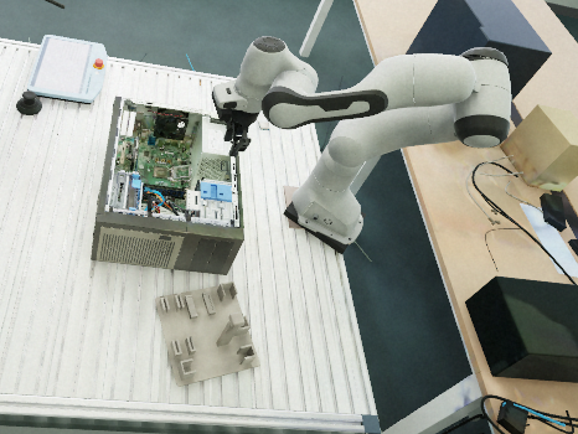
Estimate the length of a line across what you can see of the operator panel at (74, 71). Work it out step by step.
Actual span ≈ 22.6 cm
Edge pixels: (34, 64), (104, 76)
Apparent span = sqrt((104 - 34)^2 + (76 - 64)^2) = 71 px
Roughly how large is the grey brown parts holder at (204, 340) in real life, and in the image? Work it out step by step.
Actual span ≈ 21.3 cm
Edge pixels: (196, 290), (218, 376)
Apparent span = sqrt((218 - 196)^2 + (376 - 290)^2) = 89 px
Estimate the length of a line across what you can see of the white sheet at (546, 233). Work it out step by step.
Actual span ≈ 28.2 cm
Edge pixels: (530, 206), (573, 276)
Apparent span = sqrt((573 - 530)^2 + (276 - 206)^2) = 82 px
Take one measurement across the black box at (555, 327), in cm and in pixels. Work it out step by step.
Actual span ≈ 26.4 cm
Edge pixels: (552, 380), (559, 282)
Apparent span = sqrt((559 - 552)^2 + (380 - 282)^2) = 98 px
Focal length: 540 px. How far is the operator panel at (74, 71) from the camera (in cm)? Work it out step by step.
Depth = focal length * actual span / apparent span = 540 * 22.6 / 71 = 171.9 cm
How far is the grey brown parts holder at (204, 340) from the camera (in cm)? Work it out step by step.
Depth = focal length * actual span / apparent span = 540 * 21.3 / 89 = 129.2 cm
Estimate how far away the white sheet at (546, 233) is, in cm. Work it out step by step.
Depth = focal length * actual span / apparent span = 540 * 28.2 / 82 = 185.7 cm
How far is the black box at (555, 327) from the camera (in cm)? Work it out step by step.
Depth = focal length * actual span / apparent span = 540 * 26.4 / 98 = 145.5 cm
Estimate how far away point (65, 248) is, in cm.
138.8
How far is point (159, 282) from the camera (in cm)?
137.1
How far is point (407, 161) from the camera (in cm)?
202.6
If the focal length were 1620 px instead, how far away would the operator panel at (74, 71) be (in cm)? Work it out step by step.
Depth = focal length * actual span / apparent span = 1620 * 22.6 / 71 = 515.7 cm
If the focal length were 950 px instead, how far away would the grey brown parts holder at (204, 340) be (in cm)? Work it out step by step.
Depth = focal length * actual span / apparent span = 950 * 21.3 / 89 = 227.4 cm
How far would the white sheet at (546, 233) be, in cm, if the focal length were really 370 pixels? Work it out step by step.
Depth = focal length * actual span / apparent span = 370 * 28.2 / 82 = 127.2 cm
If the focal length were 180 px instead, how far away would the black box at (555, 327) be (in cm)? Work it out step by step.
Depth = focal length * actual span / apparent span = 180 * 26.4 / 98 = 48.5 cm
